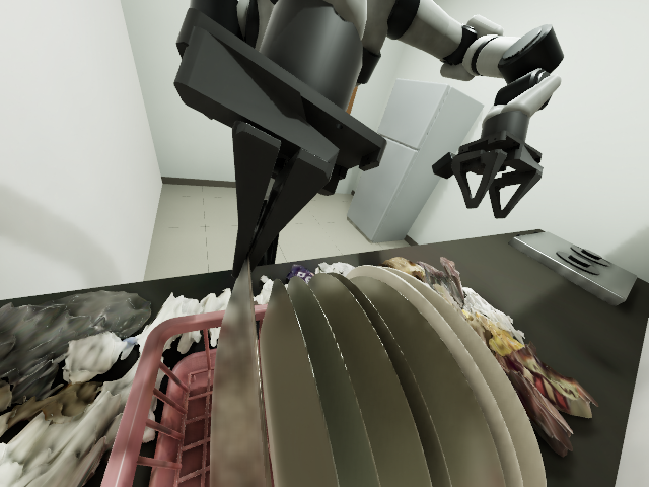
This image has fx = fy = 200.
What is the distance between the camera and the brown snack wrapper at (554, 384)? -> Maybe 39.5 cm.
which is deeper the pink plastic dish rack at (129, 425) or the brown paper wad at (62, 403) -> Looks like the brown paper wad.
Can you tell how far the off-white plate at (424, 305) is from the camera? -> Depth: 16.1 cm.
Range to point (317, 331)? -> Maybe 13.9 cm.
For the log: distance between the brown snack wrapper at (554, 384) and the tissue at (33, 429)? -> About 78.3 cm, straight-line.
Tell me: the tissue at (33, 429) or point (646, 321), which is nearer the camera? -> The tissue at (33, 429) is the nearer one.
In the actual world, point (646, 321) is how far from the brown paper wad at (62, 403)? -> Just about 170.8 cm.
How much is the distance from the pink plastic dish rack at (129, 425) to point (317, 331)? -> About 18.2 cm apart.
